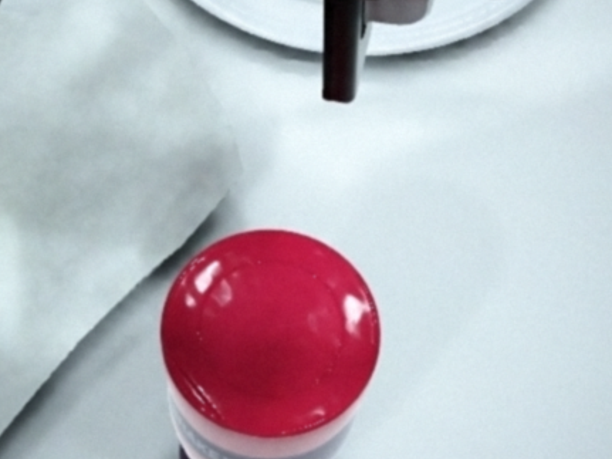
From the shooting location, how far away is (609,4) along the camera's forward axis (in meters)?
0.448

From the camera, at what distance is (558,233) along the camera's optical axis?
404 millimetres

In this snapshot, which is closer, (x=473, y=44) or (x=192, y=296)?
(x=192, y=296)

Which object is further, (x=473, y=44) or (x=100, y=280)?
(x=473, y=44)

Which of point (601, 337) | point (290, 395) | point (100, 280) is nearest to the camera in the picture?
point (290, 395)

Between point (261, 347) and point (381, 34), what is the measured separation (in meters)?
0.200

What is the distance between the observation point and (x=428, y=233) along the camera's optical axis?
0.401m

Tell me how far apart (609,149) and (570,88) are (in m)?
0.028

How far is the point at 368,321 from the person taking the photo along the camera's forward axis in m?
0.257

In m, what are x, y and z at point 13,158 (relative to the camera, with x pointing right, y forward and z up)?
(-0.100, 0.383, 0.024)

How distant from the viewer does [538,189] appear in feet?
1.349

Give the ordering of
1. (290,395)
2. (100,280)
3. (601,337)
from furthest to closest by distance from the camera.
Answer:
1. (601,337)
2. (100,280)
3. (290,395)

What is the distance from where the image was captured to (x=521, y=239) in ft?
1.320

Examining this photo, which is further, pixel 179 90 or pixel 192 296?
pixel 179 90

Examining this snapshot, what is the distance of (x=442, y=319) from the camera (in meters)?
0.388

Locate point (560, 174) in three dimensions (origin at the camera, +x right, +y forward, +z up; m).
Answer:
(0.092, 0.414, 0.020)

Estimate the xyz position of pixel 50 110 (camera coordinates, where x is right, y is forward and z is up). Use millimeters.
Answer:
(-88, 387, 41)

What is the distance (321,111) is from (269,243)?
0.537 ft

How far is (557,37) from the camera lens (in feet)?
1.442

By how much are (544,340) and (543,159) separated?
0.069 metres

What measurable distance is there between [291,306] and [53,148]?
15.9 centimetres

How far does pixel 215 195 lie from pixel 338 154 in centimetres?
5.6

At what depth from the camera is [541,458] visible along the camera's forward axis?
370 millimetres
